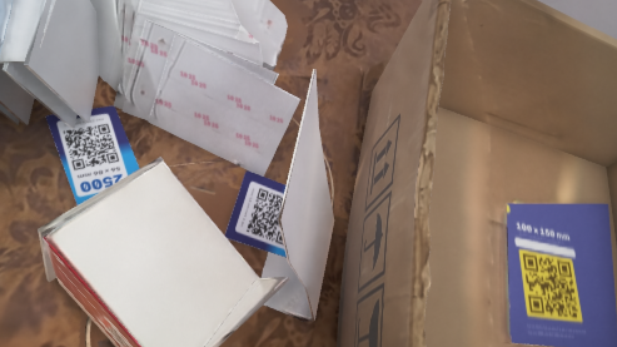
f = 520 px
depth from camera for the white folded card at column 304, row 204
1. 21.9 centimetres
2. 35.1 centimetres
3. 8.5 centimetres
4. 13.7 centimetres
2
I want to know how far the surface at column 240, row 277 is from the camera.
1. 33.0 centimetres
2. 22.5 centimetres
1
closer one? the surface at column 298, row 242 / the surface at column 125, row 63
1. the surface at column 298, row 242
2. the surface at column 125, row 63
1
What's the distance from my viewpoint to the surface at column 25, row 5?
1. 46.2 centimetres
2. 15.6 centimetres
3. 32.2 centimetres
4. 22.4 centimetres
3
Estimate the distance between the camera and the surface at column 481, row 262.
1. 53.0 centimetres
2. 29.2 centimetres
1
